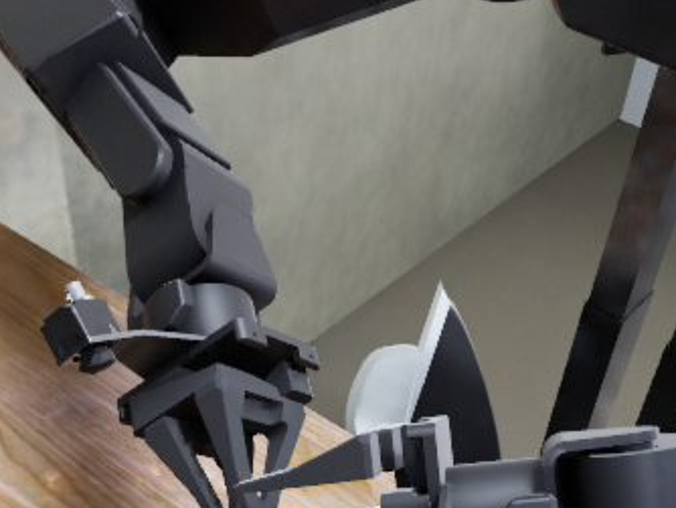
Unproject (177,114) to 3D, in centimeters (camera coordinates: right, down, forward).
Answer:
(-10.9, -9.5, 69.6)

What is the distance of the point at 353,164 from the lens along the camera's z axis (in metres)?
2.067

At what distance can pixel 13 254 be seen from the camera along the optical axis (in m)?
0.981

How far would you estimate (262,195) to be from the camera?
1857mm

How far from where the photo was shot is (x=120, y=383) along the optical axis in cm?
84.1

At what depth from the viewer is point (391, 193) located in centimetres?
224.8

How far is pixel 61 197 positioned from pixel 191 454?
3.372 feet

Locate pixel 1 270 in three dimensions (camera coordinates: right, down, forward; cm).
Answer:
(-31.6, 1.9, 95.9)

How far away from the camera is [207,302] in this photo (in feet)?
1.814

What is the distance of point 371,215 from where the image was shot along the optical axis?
221.5 centimetres

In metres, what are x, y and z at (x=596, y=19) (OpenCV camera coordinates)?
(0.184, -0.167, 0.674)

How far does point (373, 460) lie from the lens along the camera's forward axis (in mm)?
408

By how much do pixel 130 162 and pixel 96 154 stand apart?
44 mm

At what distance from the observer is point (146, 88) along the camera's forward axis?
2.301ft
